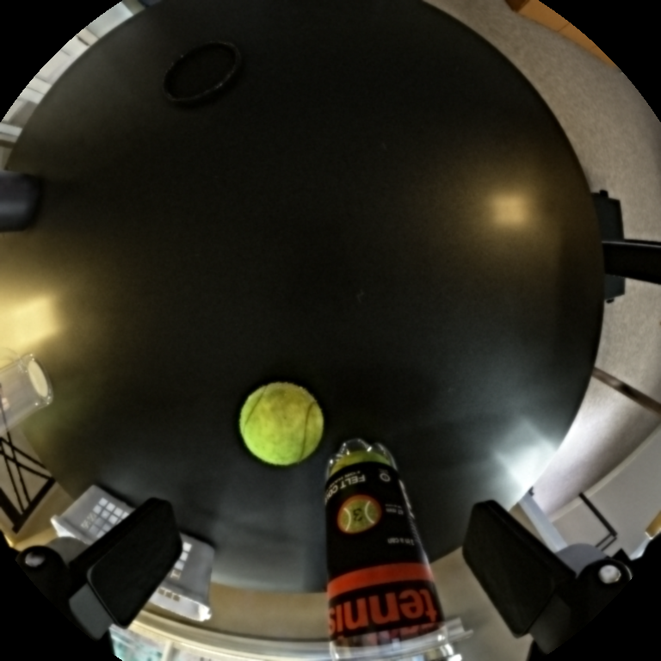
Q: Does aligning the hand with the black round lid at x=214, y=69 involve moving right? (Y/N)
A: N.
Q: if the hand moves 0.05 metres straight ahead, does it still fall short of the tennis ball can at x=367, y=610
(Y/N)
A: N.
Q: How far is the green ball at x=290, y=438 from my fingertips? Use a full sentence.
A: Distance from the claw tips to the green ball at x=290, y=438 is estimated at 11.4 centimetres.
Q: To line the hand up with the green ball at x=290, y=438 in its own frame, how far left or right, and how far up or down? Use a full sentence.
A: The in-plane displacement from the gripper axis to the green ball at x=290, y=438 amounts to 2.5 centimetres to the left and 1.2 centimetres down.
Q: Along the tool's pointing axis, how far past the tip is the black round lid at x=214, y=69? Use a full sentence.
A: Along where the gripper points, the separation between its tips and the black round lid at x=214, y=69 is 6.6 centimetres.
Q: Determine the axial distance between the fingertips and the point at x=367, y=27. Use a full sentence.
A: The remaining forward travel before the fingers are even with the point at x=367, y=27 is 5.4 centimetres.
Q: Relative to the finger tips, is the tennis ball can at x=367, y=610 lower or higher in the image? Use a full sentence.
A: In the image, the tennis ball can at x=367, y=610 appears lower than the finger tips.
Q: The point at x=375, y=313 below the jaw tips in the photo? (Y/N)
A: N.
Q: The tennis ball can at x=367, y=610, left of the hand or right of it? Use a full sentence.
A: Compared with the jaws, the tennis ball can at x=367, y=610 is off to the right.
